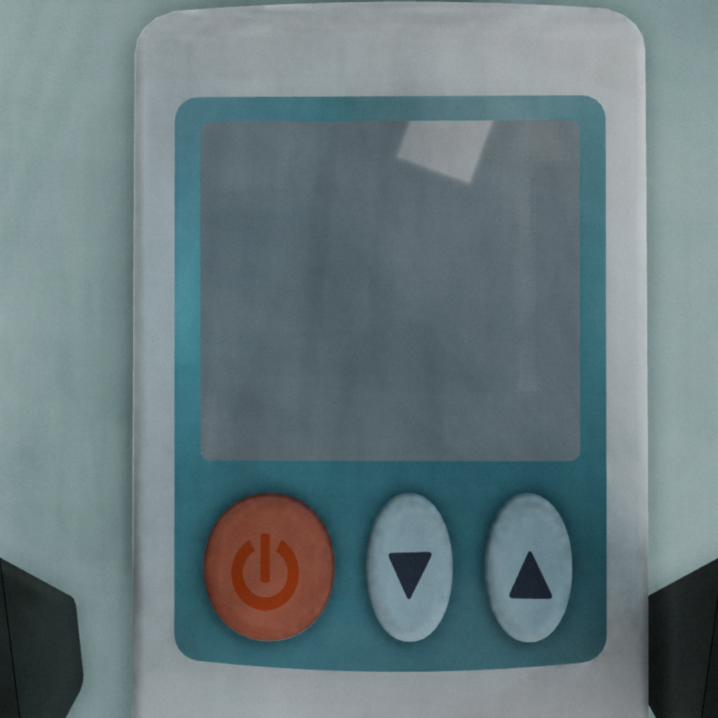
Would the gripper have to move left or right to meet the spot at (634, 36)? Return JSON. -> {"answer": "right"}
Which way, and how far, should the hand shift sideways to be centered on the spot at (69, 390), in metres? Return JSON. Use signs: + is left. -> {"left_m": 0.041}
Along the approach axis only, how far from the fingertips to the spot at (279, 38), in metres? Return JSON. -> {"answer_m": 0.007}
Estimate the sideways and vertical offset of the spot at (279, 38) from the gripper's line of sight. Report lengths in metres. Return JSON. Count left and up as positive. -> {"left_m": 0.009, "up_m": 0.061}
How far vertically does the spot at (634, 36) sit from the gripper's forward line, in the gripper's own frame, in metres? Return JSON. Use signs: + is up. -> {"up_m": 0.061}
